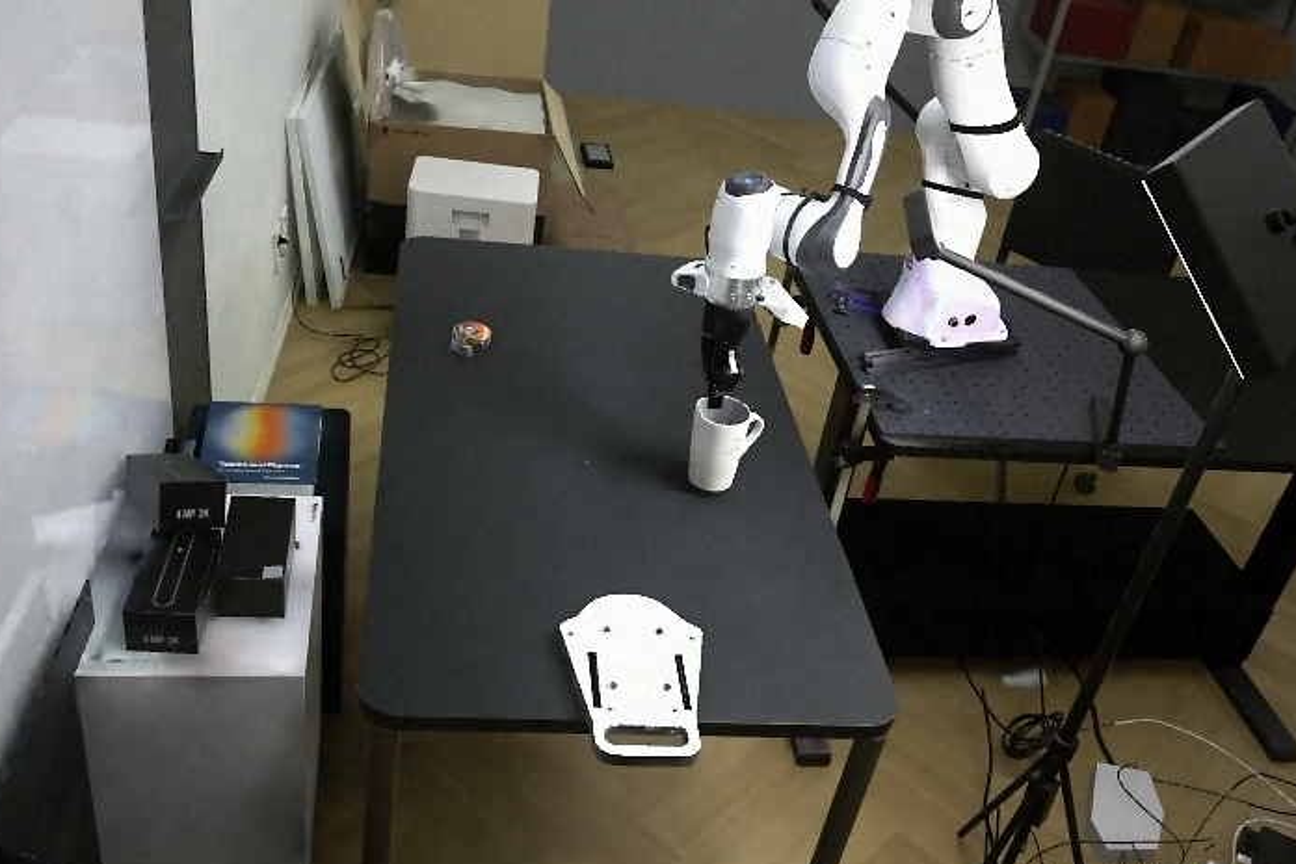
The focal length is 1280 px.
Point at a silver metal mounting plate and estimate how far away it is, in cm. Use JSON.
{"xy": [642, 682], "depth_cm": 161.0}
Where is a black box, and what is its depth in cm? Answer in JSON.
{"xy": [259, 556], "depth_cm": 192.6}
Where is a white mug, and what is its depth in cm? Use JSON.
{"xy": [720, 437], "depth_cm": 190.7}
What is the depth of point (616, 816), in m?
2.398
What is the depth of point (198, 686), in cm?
182.9
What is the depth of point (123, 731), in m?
1.860
